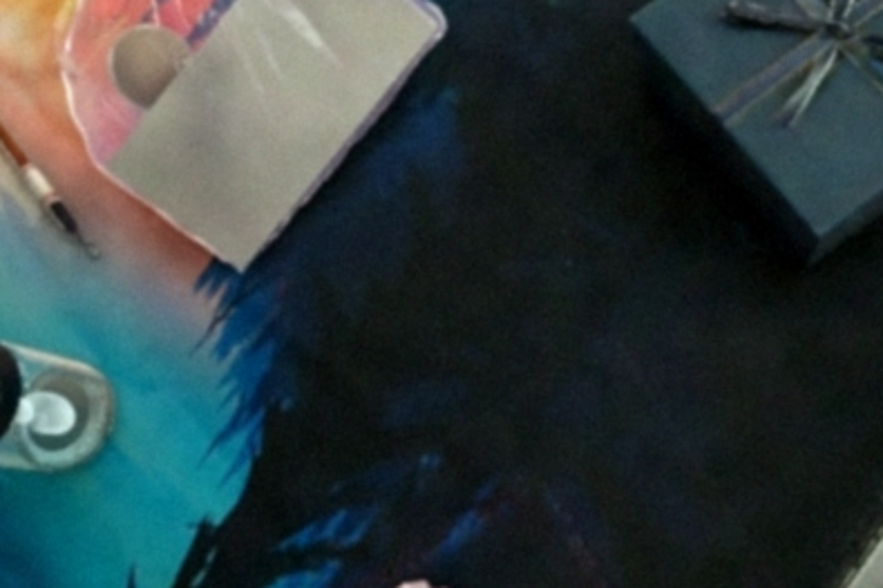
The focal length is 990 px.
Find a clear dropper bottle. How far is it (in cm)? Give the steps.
Pixel: (70, 394)
Edge pixels: (29, 469), (59, 358)
Size in the image = √((59 - 29)² + (469 - 358)²) = 115 px
True size ≈ 6.3 cm
Distance from the camera = focal length × true size / size in the image = 990 × 6.3 / 115 = 54.2 cm
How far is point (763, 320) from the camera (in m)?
0.534
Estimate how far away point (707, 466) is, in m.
0.518
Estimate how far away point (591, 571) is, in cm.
51.6
